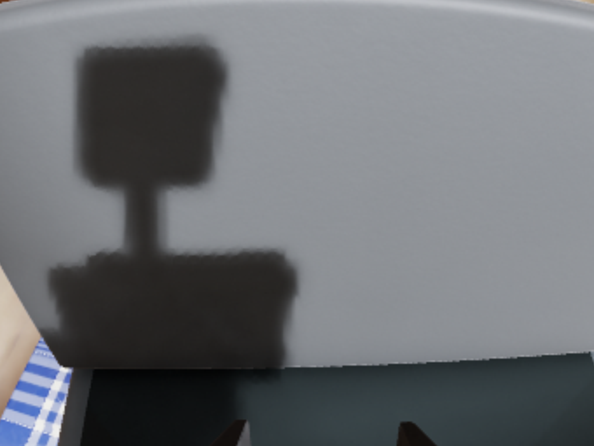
Q1. Say the depth of pixel (491,34).
(1) 3.2 inches
(2) 11.5 inches
(3) 6.1 inches
(4) 21.6 inches
A1. (3) 6.1 inches

Q2. Give the depth of pixel (568,362) relative to the camera.
(1) 45.1 inches
(2) 22.5 inches
(3) 11.2 inches
A2. (3) 11.2 inches

Q3. Which is closer: pixel (451,296), pixel (359,378)?
(1) pixel (359,378)
(2) pixel (451,296)
A3. (2) pixel (451,296)

Q4. What distance separates pixel (456,280) from the camera?
(1) 5.9 inches
(2) 9.3 inches
A4. (2) 9.3 inches

Q5. If I'm looking through this camera, how far away is pixel (474,153)?
(1) 77.4 inches
(2) 35.3 inches
(3) 7.4 inches
(4) 16.1 inches
A5. (3) 7.4 inches

Q6. please estimate depth for pixel (226,126)
(1) 3.4 inches
(2) 1.7 inches
(3) 14.5 inches
(4) 7.1 inches
A6. (4) 7.1 inches

